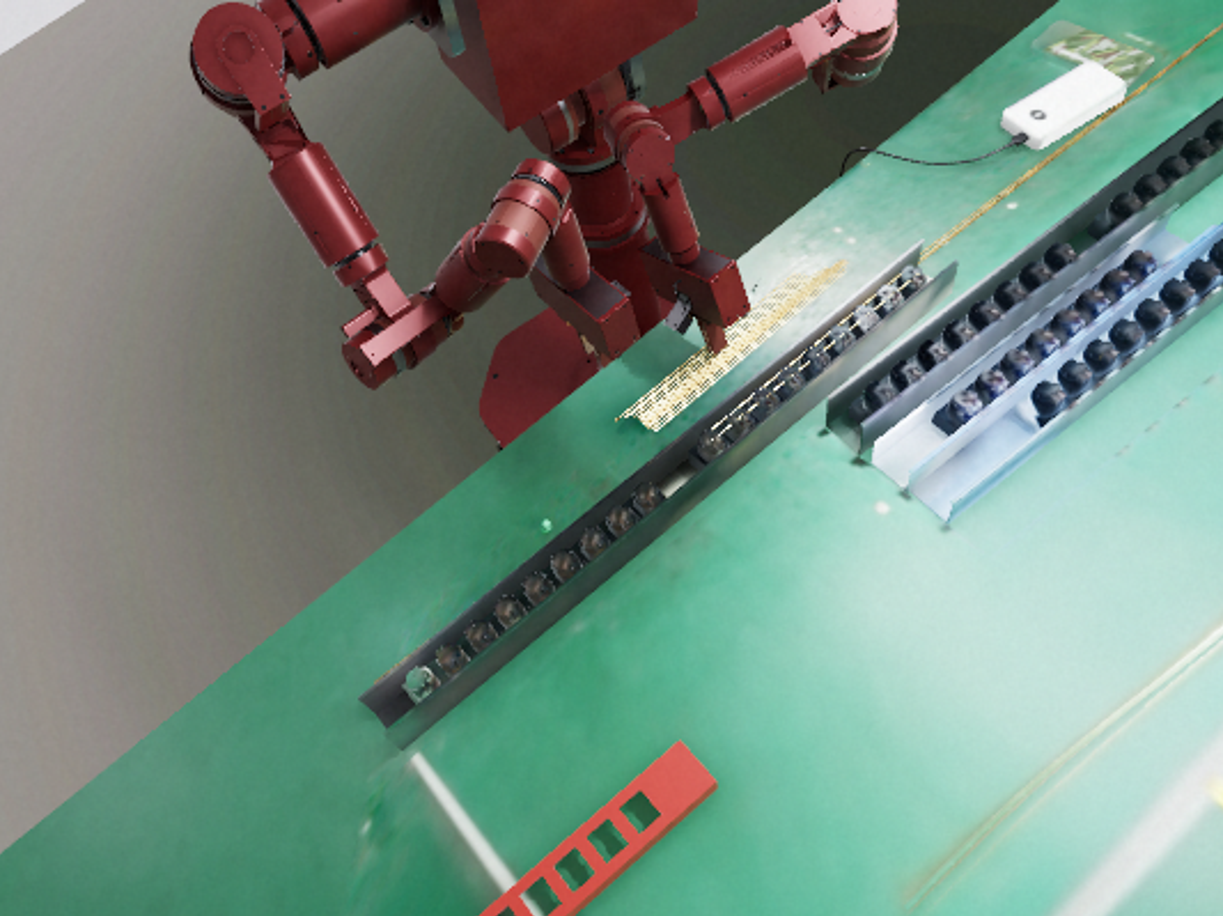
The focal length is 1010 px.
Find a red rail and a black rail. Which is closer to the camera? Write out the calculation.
Red rail: at (675, 800), depth ≈ 103.4 cm
Black rail: at (517, 607), depth ≈ 114.9 cm
Comparison: 103.4 < 114.9
Closer to the camera: red rail
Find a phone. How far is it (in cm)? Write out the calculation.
Pixel: (1102, 49)
Opposite edges: (1041, 34), (1142, 74)
Apparent size = √((1142 - 1041)² + (74 - 34)²) = 109 px
Real size ≈ 15.4 cm
Depth = focal length × real size / apparent size = 1010 × 15.4 / 109 = 142.7 cm
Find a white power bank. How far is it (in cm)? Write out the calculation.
Pixel: (1058, 104)
Opposite edges: (1012, 135), (1115, 74)
Apparent size = √((1115 - 1012)² + (135 - 74)²) = 120 px
Real size ≈ 16.0 cm
Depth = focal length × real size / apparent size = 1010 × 16.0 / 120 = 134.7 cm
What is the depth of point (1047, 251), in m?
1.237
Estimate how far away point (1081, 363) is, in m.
1.158
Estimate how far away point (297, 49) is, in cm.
102.2
